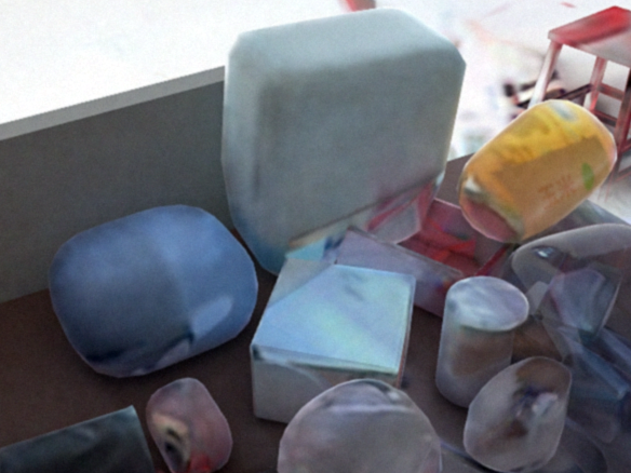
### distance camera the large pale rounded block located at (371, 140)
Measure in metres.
0.664

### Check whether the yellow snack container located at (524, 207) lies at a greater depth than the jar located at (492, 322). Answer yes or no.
yes

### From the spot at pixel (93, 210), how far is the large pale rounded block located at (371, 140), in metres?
0.270

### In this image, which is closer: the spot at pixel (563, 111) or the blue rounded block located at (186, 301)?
blue rounded block located at (186, 301)

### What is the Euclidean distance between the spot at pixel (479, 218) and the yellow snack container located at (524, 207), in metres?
0.038

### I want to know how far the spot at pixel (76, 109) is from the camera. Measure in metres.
0.688

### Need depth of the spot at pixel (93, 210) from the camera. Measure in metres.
0.727

